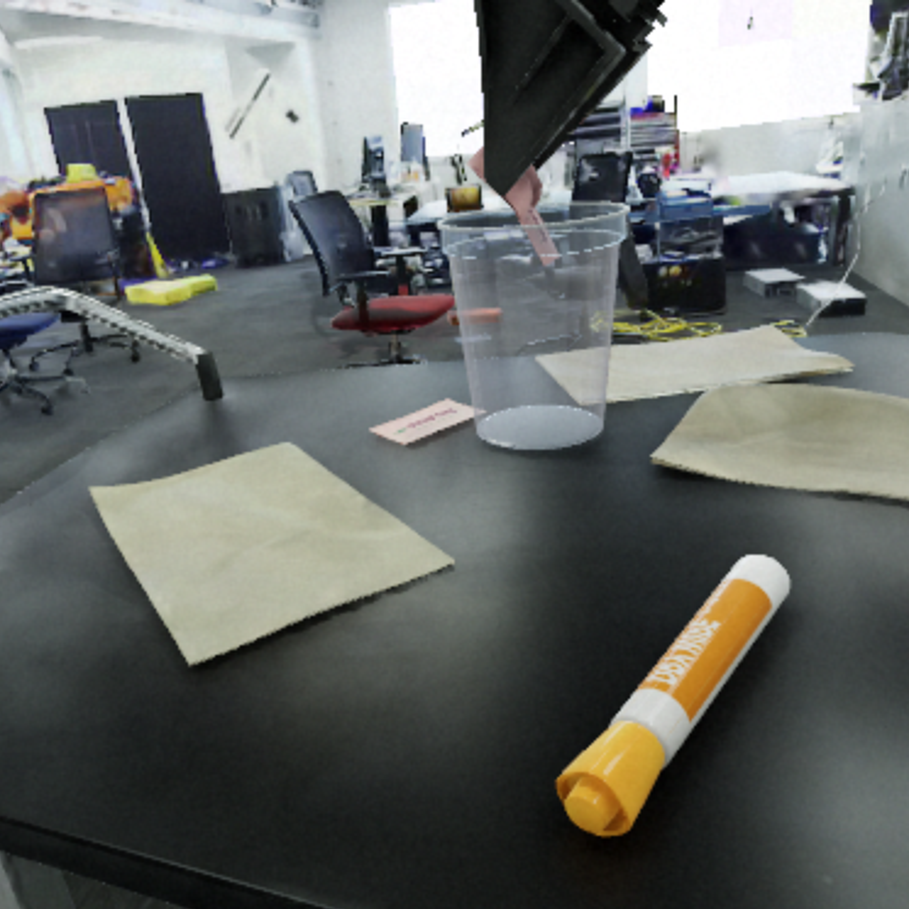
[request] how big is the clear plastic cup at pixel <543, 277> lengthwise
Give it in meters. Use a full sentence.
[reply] Tip to tip, the clear plastic cup at pixel <543, 277> measures about 0.111 m.
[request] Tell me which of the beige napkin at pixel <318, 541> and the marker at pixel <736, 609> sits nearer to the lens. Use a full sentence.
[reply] Out of the beige napkin at pixel <318, 541> and the marker at pixel <736, 609>, closest to the camera is the marker.
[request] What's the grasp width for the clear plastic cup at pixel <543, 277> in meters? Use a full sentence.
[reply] The clear plastic cup at pixel <543, 277> has a width of 0.074 m.
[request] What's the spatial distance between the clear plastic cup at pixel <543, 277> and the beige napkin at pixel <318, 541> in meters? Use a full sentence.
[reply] A string stretched from the clear plastic cup at pixel <543, 277> to the beige napkin at pixel <318, 541> would measure 0.154 m.
